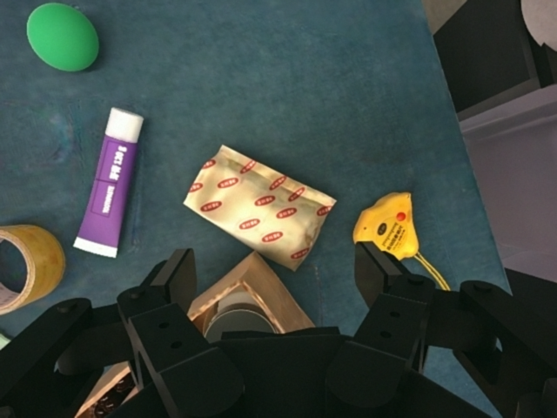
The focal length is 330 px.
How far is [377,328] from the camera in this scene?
0.247 feet

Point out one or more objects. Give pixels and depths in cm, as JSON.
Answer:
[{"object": "yellow tape measure", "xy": [386, 232], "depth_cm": 36.0}, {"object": "red patterned snack bag", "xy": [278, 228], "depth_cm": 36.2}, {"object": "green ball", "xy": [57, 41], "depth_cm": 32.8}]

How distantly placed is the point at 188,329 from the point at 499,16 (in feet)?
1.742

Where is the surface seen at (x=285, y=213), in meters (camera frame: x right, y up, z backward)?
(0.007, -0.005, -0.362)

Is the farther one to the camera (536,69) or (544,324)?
(536,69)

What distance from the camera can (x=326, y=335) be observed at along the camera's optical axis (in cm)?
8.3

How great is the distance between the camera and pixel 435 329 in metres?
0.103

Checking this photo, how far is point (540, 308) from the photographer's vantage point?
56.1 cm

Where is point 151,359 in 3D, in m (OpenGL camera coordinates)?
(-0.026, -0.031, -0.068)

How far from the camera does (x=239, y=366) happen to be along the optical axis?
0.241 feet

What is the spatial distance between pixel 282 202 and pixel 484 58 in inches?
14.38

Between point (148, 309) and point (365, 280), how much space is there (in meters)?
0.085

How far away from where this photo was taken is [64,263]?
392mm

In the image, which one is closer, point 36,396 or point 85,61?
point 36,396

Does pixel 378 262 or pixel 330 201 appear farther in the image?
pixel 330 201

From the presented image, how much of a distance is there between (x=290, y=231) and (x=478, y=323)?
10.52 inches

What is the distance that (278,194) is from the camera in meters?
0.368

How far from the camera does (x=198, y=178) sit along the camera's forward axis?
0.355 meters
